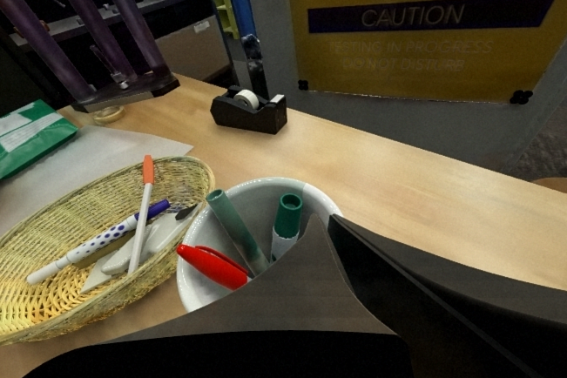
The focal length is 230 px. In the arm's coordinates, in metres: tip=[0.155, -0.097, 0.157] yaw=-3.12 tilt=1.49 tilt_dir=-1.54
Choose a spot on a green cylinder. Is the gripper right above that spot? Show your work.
Green cylinder: pixel (228, 214)
Going straight down, the gripper lands at: (325, 298)
Gap right in the image: about -0.055 m
Gap up in the image: about 0.022 m
Image right, in the arm's axes = (cos(yaw), sin(yaw)) = (cos(-3.12), sin(-3.12)) = (-1.000, -0.022)
Image up, in the arm's axes = (-sin(yaw), cos(yaw)) = (0.022, -1.000)
Move = gap right * image right + gap up * image up = -0.055 * (-1.000, -0.022) + 0.022 * (0.022, -1.000) = (0.055, -0.021) m
Goal = tip + move = (0.155, -0.097) + (0.055, -0.021) = (0.210, -0.118) m
Distance to move = sqrt(0.055^2 + (-0.021)^2) = 0.059 m
Lined up (within 0.02 m)? 0.059 >= 0.02, so no
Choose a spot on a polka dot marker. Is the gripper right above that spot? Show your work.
Polka dot marker: pixel (95, 244)
Going straight down, the gripper lands at: (325, 298)
Gap right in the image: about -0.246 m
Gap up in the image: about 0.066 m
Image right, in the arm's axes = (cos(yaw), sin(yaw)) = (cos(-3.12), sin(-3.12)) = (-1.000, -0.022)
Image up, in the arm's axes = (-sin(yaw), cos(yaw)) = (0.022, -1.000)
Move = gap right * image right + gap up * image up = -0.246 * (-1.000, -0.022) + 0.066 * (0.022, -1.000) = (0.247, -0.061) m
Goal = tip + move = (0.155, -0.097) + (0.247, -0.061) = (0.402, -0.158) m
Distance to move = sqrt(0.247^2 + (-0.061)^2) = 0.254 m
Lined up (within 0.02 m)? 0.254 >= 0.02, so no
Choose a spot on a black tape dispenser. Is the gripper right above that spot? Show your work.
Black tape dispenser: pixel (272, 119)
Going straight down, the gripper lands at: (325, 298)
Gap right in the image: about -0.064 m
Gap up in the image: about 0.283 m
Image right, in the arm's axes = (cos(yaw), sin(yaw)) = (cos(-3.12), sin(-3.12)) = (-1.000, -0.022)
Image up, in the arm's axes = (-sin(yaw), cos(yaw)) = (0.022, -1.000)
Move = gap right * image right + gap up * image up = -0.064 * (-1.000, -0.022) + 0.283 * (0.022, -1.000) = (0.070, -0.282) m
Goal = tip + move = (0.155, -0.097) + (0.070, -0.282) = (0.225, -0.379) m
Distance to move = sqrt(0.070^2 + (-0.282)^2) = 0.291 m
Lined up (within 0.02 m)? 0.291 >= 0.02, so no
